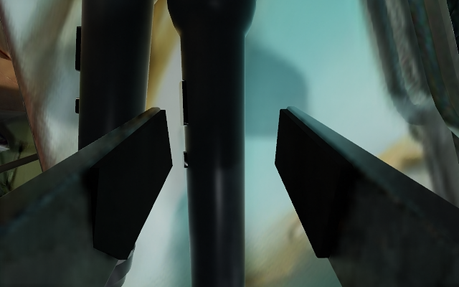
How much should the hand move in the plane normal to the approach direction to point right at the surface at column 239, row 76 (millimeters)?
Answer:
Move the gripper 8 millimeters right and 26 millimeters up.
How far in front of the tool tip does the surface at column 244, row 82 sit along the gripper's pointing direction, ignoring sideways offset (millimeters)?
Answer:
23 millimeters more.
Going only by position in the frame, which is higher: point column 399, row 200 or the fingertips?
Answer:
The fingertips are higher in the frame.
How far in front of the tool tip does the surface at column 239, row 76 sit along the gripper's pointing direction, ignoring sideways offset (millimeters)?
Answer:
19 millimeters more.
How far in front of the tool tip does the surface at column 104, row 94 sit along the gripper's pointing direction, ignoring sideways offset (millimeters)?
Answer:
18 millimeters more.
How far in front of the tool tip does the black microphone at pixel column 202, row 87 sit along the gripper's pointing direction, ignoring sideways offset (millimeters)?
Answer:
11 millimeters more.
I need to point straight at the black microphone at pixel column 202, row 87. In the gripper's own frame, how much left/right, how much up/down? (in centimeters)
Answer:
Move 1.0 centimeters left and 2.2 centimeters up.
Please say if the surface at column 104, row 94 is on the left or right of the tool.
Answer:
Left, that's it.
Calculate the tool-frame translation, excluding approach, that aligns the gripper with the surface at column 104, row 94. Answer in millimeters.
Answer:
Move 61 millimeters left and 17 millimeters up.
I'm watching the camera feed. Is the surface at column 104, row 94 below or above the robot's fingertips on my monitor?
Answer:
In the shot, the surface at column 104, row 94 is above the robot's fingertips.
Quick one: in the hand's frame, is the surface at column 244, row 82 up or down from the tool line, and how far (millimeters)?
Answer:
For the arm to point straight at the surface at column 244, row 82, its up/down shift in gripper coordinates is 22 millimeters up.
